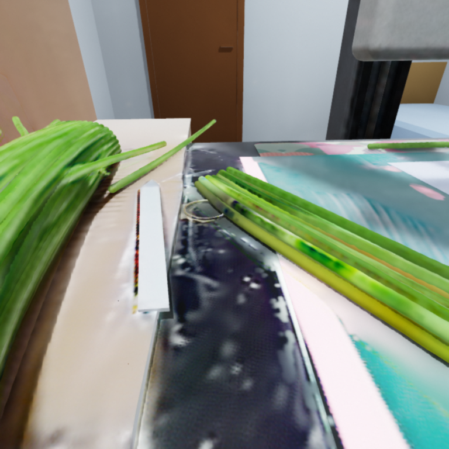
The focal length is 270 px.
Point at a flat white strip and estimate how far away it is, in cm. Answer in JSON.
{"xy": [154, 289], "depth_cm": 11.7}
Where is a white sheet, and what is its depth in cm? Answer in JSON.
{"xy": [440, 180], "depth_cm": 23.3}
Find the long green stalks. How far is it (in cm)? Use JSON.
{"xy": [402, 264], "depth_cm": 11.6}
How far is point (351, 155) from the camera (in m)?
0.30
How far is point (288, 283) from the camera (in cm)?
12.5
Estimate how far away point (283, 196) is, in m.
0.18
